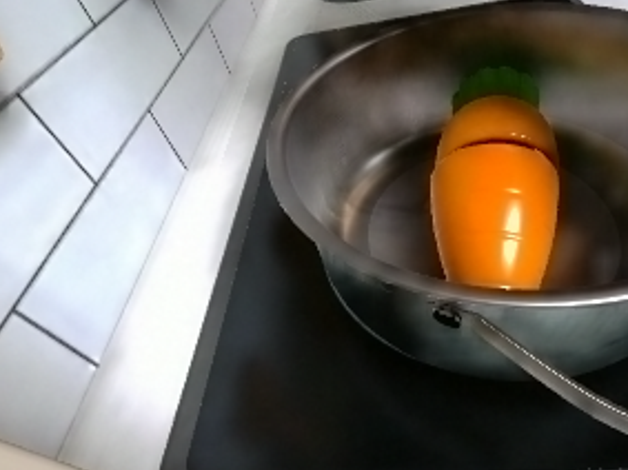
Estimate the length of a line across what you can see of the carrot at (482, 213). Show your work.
Real size ~ 3.2 cm
Edge pixels: (433, 213), (556, 213)
Size in pixels = 556 - 433 = 123 px
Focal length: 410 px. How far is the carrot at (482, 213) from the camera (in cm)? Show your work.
Depth = focal length * real size / size in pixels = 410 * 3.2 / 123 = 10.7 cm
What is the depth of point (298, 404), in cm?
11.0
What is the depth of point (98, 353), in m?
0.134
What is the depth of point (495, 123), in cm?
11.6
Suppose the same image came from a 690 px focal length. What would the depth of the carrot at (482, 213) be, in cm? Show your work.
Depth = focal length * real size / size in pixels = 690 * 3.2 / 123 = 18.0 cm
